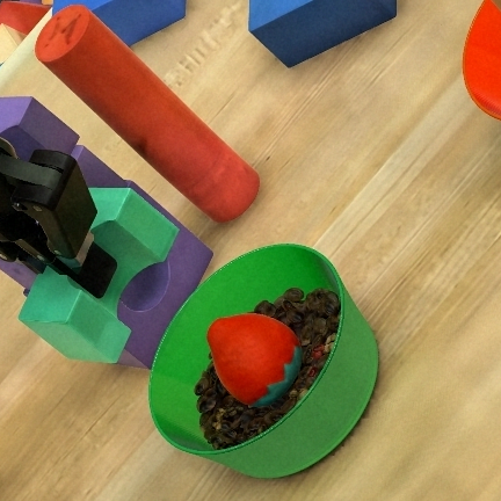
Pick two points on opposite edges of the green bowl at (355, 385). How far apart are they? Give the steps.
Real size ≈ 11.8 cm
Edges: (228, 467), (311, 248)
Size in the image = √((311 - 228)² + (467 - 248)²) = 234 px
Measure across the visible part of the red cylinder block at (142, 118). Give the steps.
Real size ≈ 3.7 cm
Edges: (123, 140), (171, 89)
Size in the image = √((171 - 123)² + (140 - 89)²) = 70 px
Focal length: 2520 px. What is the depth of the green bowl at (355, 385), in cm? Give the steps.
Distance = focal length × real size / size in the image = 2520 × 11.8 / 234 = 127.1 cm
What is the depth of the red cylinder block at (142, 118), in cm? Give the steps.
Distance = focal length × real size / size in the image = 2520 × 3.7 / 70 = 133.2 cm
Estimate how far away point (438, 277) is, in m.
1.260
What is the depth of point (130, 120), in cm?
132.7
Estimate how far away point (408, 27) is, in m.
1.382
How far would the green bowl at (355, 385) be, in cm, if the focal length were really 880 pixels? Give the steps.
Distance = focal length × real size / size in the image = 880 × 11.8 / 234 = 44.4 cm
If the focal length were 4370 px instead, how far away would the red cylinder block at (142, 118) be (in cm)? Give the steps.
Distance = focal length × real size / size in the image = 4370 × 3.7 / 70 = 231.0 cm
